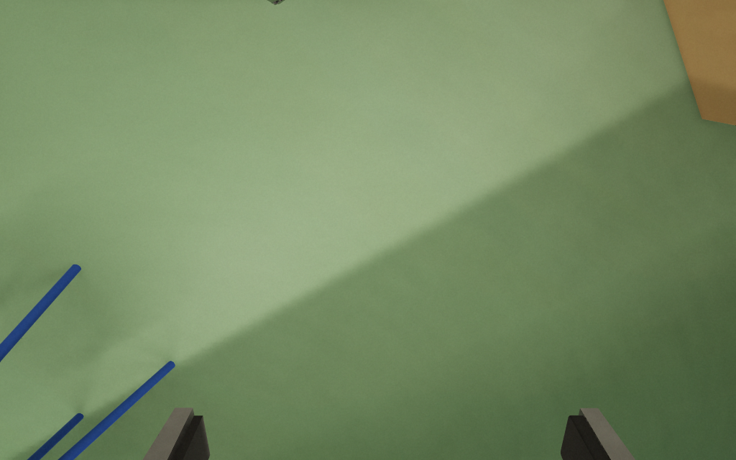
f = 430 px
### Would point (x=146, y=383) be more than 63 cm from the camera in this shot?
yes

### Distance of point (x=691, y=17) from camera < 120 cm?
yes

### Depth of point (x=164, y=458) from the viewer?
around 8.6 cm

### Can you tell if point (x=732, y=39) is more than 170 cm away from the camera?
no

### What's the distance from my viewpoint to point (x=587, y=431)?
around 9.3 cm

### Of the two, point (x=205, y=452) and point (x=691, y=11), which one is farther back?
point (x=691, y=11)

### Tell me the distance between point (x=732, y=39) and point (x=146, y=383).
around 139.2 cm

